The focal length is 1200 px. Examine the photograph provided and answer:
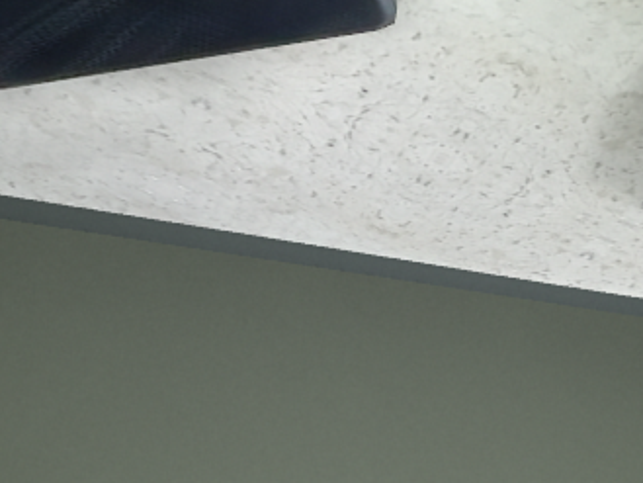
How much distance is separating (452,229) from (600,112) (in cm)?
12.1

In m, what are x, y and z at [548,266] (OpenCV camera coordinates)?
(0.118, 0.013, 0.617)

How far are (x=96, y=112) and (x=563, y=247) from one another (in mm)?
241

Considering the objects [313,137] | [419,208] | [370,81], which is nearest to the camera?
[370,81]

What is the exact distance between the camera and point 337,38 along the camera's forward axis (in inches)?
17.46

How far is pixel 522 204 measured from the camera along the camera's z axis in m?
0.556

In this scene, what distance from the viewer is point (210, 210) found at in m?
0.572

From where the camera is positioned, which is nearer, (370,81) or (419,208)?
(370,81)

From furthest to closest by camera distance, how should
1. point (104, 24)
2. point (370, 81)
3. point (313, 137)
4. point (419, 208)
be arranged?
point (419, 208) → point (313, 137) → point (370, 81) → point (104, 24)

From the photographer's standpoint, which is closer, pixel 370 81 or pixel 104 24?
pixel 104 24

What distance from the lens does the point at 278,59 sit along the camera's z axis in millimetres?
458

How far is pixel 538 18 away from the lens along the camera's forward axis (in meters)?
0.427

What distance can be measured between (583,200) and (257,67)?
0.177m

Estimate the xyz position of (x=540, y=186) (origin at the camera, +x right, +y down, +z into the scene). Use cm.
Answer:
(9.9, -2.5, 54.0)

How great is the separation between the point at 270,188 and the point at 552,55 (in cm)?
15.7

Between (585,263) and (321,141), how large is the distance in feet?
0.581

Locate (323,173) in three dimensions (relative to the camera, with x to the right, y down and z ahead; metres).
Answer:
(0.001, -0.030, 0.536)

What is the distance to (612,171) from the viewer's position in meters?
0.524

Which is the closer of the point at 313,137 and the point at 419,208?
the point at 313,137

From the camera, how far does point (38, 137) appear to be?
0.517 m

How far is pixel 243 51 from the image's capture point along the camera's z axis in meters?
0.438

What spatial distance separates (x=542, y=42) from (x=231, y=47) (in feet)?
0.374

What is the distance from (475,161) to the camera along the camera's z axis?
1.710ft
